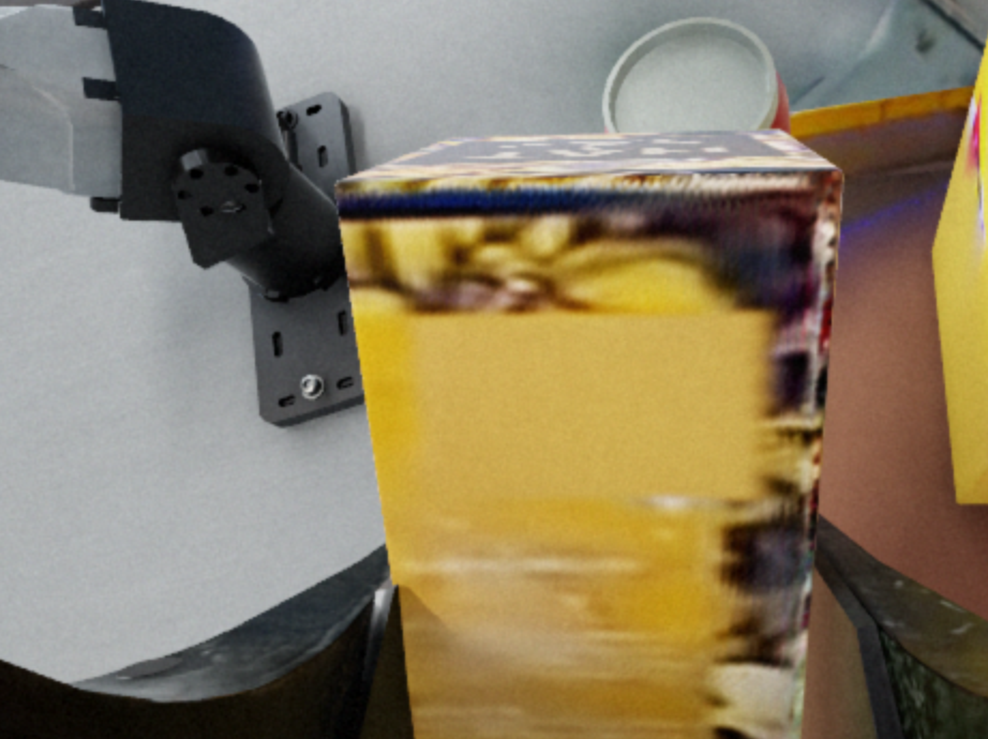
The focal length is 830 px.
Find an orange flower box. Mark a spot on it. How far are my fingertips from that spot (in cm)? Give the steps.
Where the fingertips would meet: pixel (618, 486), depth ≈ 14.5 cm
Orange flower box: pixel (562, 395), depth ≈ 8.8 cm
Ahead = object depth - fingertip depth = 8.8 - 14.5 = -5.7 cm
Right of the fingertips ≈ -0.7 cm
Down from the fingertips ≈ -1.4 cm
Total distance = sqrt(ahead^2 + right^2 + down^2) = sqrt((-5.7)^2 + (-0.7)^2 + (-1.4)^2) = 5.9 cm
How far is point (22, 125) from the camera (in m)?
0.315
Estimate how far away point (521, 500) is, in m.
0.093
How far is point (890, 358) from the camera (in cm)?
34.4
